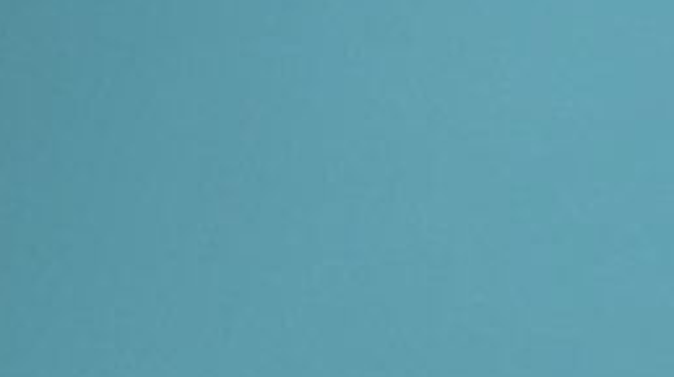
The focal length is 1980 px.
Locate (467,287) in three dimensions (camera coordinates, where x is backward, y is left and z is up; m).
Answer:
(-0.101, -0.007, -0.005)

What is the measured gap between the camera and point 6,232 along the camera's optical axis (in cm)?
9.2

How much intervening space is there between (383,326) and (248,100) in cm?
1.7

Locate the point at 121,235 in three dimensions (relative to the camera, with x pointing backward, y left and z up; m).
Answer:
(-0.096, 0.010, -0.002)

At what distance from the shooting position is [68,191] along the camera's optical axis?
3.66 inches

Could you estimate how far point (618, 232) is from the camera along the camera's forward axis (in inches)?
3.80

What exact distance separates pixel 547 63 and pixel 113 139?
2.0 cm

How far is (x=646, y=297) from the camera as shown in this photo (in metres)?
0.10

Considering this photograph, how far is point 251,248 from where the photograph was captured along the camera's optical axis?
0.324 feet

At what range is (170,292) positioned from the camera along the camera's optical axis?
0.10 m

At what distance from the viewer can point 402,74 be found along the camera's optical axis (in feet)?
0.30

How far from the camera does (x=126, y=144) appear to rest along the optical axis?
9.2cm

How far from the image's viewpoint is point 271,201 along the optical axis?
0.319 ft

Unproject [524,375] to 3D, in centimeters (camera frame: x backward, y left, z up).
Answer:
(-10.5, -1.0, -1.0)
